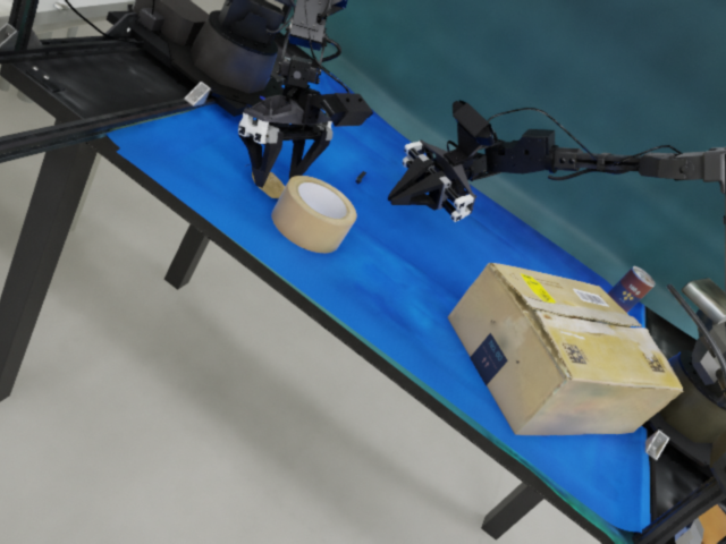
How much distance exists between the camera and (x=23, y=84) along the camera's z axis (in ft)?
2.992

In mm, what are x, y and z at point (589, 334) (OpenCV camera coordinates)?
(303, 84, 894)

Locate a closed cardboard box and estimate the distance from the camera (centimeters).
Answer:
(533, 334), 84.7 centimeters

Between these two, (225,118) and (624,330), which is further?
(225,118)

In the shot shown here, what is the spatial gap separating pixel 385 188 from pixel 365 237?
19.5cm

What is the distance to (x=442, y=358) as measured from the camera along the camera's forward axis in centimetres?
90.1

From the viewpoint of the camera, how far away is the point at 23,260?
113.7 centimetres

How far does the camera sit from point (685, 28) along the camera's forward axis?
4.000ft

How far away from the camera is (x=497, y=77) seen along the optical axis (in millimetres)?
1368

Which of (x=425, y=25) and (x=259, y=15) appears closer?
(x=259, y=15)

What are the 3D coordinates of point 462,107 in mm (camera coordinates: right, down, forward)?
(153, -254, 1030)

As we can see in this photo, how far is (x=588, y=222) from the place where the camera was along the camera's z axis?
1391 millimetres

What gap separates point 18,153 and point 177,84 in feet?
1.266

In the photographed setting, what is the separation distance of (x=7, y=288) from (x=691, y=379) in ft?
3.708

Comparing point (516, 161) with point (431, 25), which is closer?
point (516, 161)

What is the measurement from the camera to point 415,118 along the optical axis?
1449mm

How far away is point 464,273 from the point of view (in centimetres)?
111.7

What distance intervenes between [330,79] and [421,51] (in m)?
0.202
